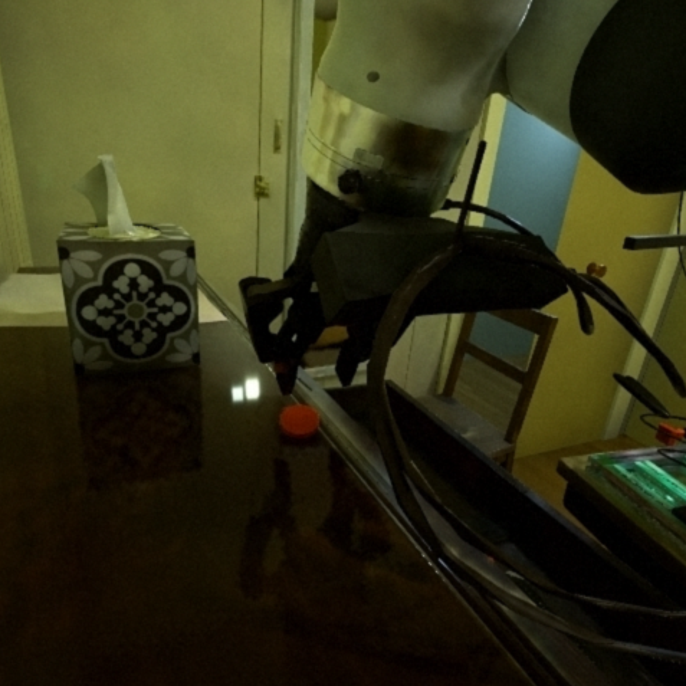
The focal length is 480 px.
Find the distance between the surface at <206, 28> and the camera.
1171mm

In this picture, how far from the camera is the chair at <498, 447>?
1527mm

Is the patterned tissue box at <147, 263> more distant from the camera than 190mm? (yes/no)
yes

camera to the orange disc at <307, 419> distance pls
391mm

